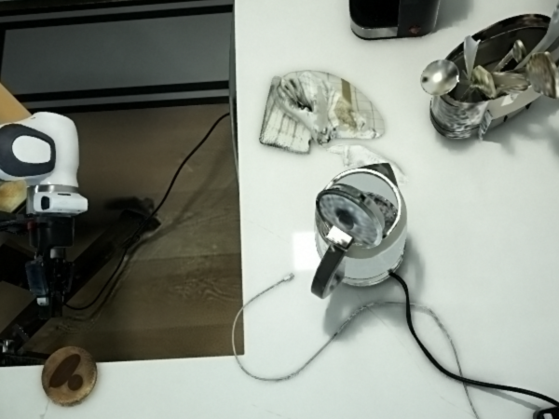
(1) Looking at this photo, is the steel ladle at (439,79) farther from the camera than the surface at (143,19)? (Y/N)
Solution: N
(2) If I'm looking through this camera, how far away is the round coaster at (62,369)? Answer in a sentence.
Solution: It's 114.8 cm away.
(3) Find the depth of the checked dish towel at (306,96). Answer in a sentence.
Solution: I'd estimate 120.8 cm.
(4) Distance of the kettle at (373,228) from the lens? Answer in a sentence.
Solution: Its depth is about 87.0 cm.
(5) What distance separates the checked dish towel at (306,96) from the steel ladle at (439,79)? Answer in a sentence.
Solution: It's about 27.0 cm.
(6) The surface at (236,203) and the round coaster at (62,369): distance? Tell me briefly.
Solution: About 110.1 cm apart.
